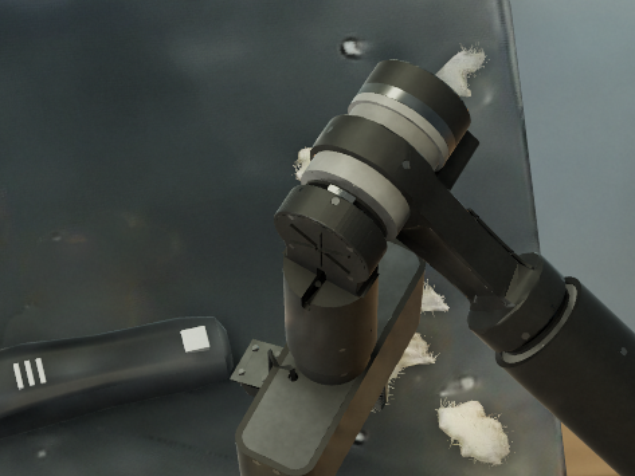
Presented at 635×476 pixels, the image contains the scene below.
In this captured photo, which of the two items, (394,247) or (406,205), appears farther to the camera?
(394,247)

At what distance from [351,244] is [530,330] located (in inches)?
4.55

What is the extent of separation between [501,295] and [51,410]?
375 mm

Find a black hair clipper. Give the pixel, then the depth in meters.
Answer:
[93, 381], 2.119 meters

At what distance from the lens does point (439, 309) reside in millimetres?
2171

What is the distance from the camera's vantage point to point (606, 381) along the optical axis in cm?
185.6

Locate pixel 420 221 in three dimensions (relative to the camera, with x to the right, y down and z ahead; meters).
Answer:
(0.051, -0.008, 1.819)

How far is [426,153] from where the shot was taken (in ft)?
5.956

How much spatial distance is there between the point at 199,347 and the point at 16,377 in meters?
0.106

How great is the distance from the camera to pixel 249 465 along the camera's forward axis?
1.930 m

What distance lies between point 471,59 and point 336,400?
37.2 centimetres

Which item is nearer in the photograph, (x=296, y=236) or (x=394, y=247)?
(x=296, y=236)

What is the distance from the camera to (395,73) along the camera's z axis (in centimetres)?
182.2

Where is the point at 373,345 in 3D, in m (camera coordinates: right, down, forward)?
(0.029, 0.056, 1.914)

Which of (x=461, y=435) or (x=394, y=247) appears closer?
(x=394, y=247)

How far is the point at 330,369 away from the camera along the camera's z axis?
1906 mm

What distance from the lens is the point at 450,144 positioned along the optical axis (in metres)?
1.826

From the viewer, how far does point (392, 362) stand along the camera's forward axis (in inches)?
78.69
